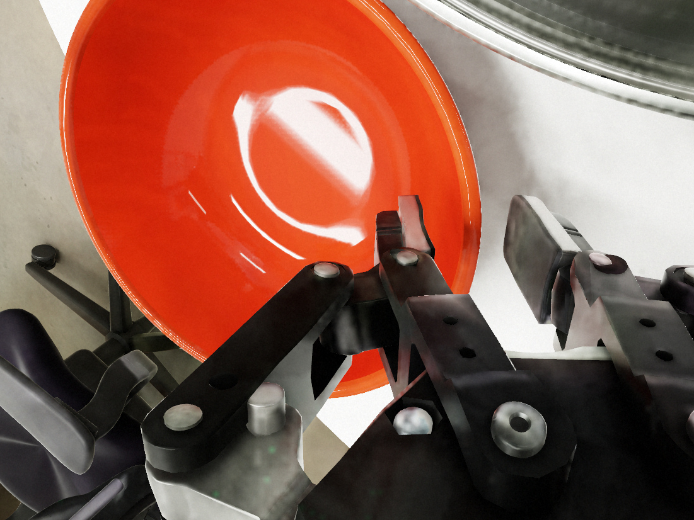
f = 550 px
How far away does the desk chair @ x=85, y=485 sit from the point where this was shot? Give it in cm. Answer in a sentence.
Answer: The photo places the desk chair @ x=85, y=485 at a depth of 106.8 cm.
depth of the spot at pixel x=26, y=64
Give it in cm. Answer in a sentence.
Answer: From the viewpoint of this photo, the spot at pixel x=26, y=64 is 121.9 cm away.
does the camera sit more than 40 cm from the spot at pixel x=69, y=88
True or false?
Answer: false
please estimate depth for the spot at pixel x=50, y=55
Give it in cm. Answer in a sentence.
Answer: From the viewpoint of this photo, the spot at pixel x=50, y=55 is 118.1 cm away.
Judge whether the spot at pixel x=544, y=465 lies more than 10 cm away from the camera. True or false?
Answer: false
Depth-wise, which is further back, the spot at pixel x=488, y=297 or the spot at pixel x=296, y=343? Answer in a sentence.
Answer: Looking at the spot at pixel x=488, y=297 and the spot at pixel x=296, y=343, the one further back is the spot at pixel x=488, y=297.
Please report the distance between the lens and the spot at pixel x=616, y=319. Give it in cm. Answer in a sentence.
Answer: The camera sees the spot at pixel x=616, y=319 at a depth of 9.8 cm.
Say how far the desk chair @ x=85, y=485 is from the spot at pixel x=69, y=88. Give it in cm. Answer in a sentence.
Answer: The desk chair @ x=85, y=485 and the spot at pixel x=69, y=88 are 108.5 cm apart.
